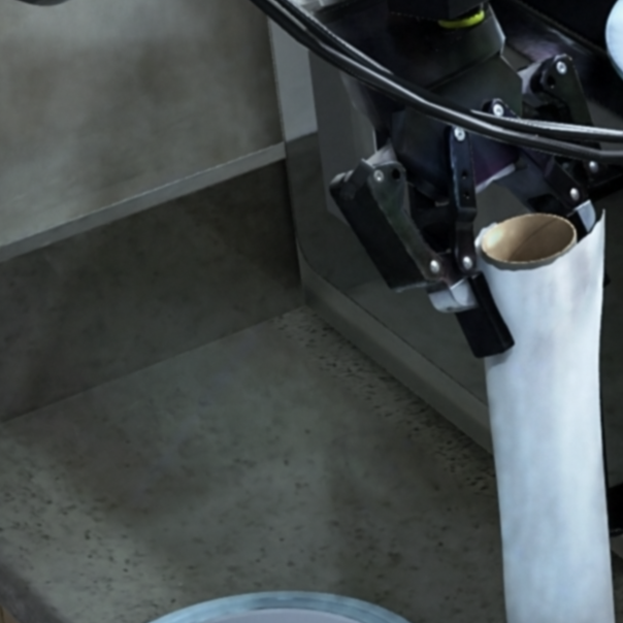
Of the white roll near [562, 336] and pixel [346, 249], the camera is farther from pixel [346, 249].
The distance between the lens and pixel [477, 470] is 1.95 meters.
The distance from the camera to pixel [92, 281] is 2.04 meters.
From the viewpoint of this photo, pixel [187, 366] is 2.08 meters away.
